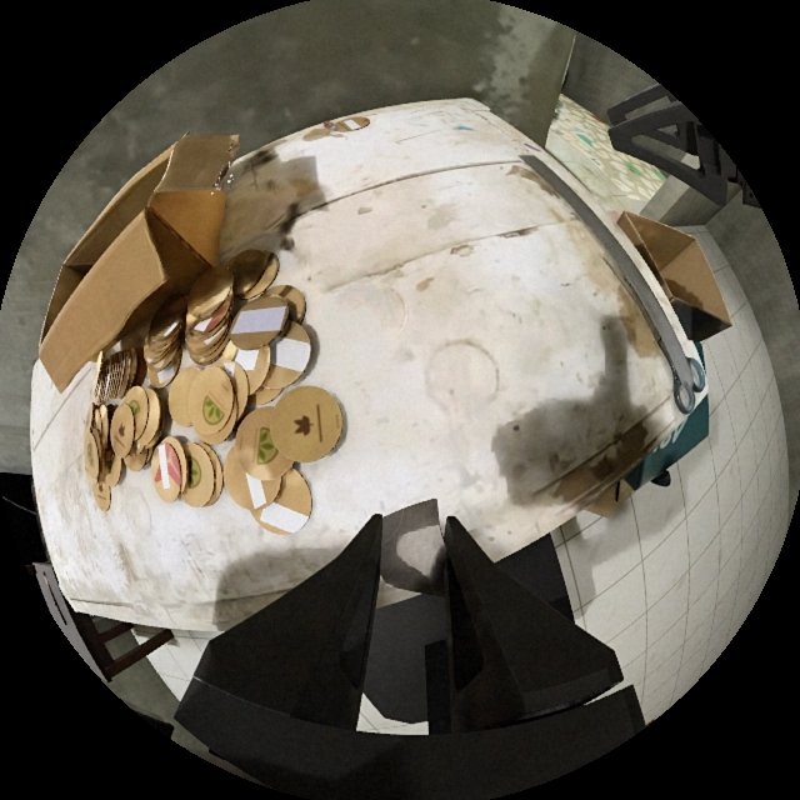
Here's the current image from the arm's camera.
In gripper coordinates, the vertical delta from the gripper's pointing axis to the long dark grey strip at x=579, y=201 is 0.21m up.
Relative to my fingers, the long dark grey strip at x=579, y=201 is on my right.
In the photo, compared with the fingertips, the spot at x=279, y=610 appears lower.
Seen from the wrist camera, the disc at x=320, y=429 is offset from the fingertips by 0.07m left.
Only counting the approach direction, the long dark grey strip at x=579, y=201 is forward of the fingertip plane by 0.22m.
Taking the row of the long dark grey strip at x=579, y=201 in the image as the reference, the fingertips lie below it.
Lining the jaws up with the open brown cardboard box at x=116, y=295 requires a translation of 0.25m left and 0.11m up.
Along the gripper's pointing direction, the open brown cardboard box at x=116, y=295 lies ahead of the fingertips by 0.07m.
